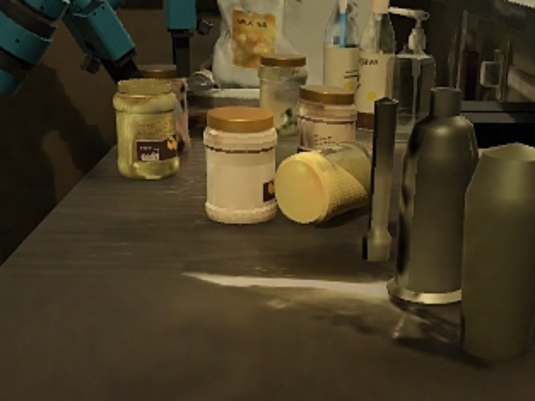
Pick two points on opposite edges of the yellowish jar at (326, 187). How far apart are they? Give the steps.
Physical size ≈ 9.1 cm
Edges: (317, 150), (334, 214)
Apparent size = √((334 − 317)² + (214 − 150)²) = 66 px
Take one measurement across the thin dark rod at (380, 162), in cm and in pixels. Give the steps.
Physical size ≈ 19.6 cm
Edges: (375, 260), (384, 97)
Apparent size = √((384 − 375)² + (260 − 97)²) = 163 px
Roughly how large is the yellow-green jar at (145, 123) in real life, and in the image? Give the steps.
Physical size ≈ 17.6 cm
Edges: (144, 78), (147, 180)
Apparent size = √((147 − 144)² + (180 − 78)²) = 102 px
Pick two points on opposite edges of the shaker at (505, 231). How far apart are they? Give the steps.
Physical size ≈ 20.3 cm
Edges: (481, 357), (522, 143)
Apparent size = √((522 − 481)² + (357 − 143)²) = 218 px
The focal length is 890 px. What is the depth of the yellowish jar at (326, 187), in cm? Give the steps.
Distance from the camera = focal length × physical size / apparent size = 890 × 9.1 / 66 = 122.7 cm
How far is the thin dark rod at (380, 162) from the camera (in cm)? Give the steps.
Distance from the camera = focal length × physical size / apparent size = 890 × 19.6 / 163 = 107.0 cm
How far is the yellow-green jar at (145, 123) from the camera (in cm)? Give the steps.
Distance from the camera = focal length × physical size / apparent size = 890 × 17.6 / 102 = 153.6 cm
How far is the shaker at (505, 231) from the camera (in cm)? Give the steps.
Distance from the camera = focal length × physical size / apparent size = 890 × 20.3 / 218 = 82.9 cm
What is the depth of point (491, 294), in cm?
82.0
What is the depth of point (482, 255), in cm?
81.0
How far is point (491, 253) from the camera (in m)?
0.80
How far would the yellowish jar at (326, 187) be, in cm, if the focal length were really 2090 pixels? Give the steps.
Distance from the camera = focal length × physical size / apparent size = 2090 × 9.1 / 66 = 288.2 cm
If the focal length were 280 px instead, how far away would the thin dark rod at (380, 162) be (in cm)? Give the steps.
Distance from the camera = focal length × physical size / apparent size = 280 × 19.6 / 163 = 33.7 cm
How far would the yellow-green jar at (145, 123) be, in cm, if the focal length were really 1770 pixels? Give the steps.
Distance from the camera = focal length × physical size / apparent size = 1770 × 17.6 / 102 = 305.4 cm
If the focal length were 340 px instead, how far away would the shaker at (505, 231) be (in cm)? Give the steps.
Distance from the camera = focal length × physical size / apparent size = 340 × 20.3 / 218 = 31.7 cm
